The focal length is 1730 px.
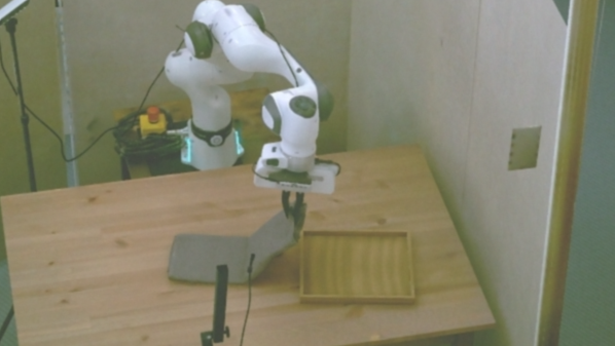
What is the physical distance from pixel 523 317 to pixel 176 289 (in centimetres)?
88.7

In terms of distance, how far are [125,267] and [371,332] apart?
67.1cm

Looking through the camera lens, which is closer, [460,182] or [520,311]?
[520,311]

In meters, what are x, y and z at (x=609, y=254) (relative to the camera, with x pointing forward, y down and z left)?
(5.663, 0.265, -0.983)

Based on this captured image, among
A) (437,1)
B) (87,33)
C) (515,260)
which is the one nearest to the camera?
(515,260)

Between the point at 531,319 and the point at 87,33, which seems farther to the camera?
the point at 87,33

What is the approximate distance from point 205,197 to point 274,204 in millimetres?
190

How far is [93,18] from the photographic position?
17.064 feet

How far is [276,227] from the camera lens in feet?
14.61

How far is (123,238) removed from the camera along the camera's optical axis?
15.025ft

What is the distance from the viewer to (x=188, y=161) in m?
5.07

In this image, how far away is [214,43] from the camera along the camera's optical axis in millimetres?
4512

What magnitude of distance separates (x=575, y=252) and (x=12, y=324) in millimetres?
1826

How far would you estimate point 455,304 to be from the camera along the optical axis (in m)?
4.40

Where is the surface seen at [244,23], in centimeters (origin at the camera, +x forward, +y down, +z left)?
(440.2, -38.1, 16.1)

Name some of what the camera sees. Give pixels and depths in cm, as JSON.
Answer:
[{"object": "wooden tray wall", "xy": [329, 232], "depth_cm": 458.0}, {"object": "emergency stop button", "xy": [154, 122], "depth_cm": 511.5}]

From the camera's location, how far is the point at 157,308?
4.38 m

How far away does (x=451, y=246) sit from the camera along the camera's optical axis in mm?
4573
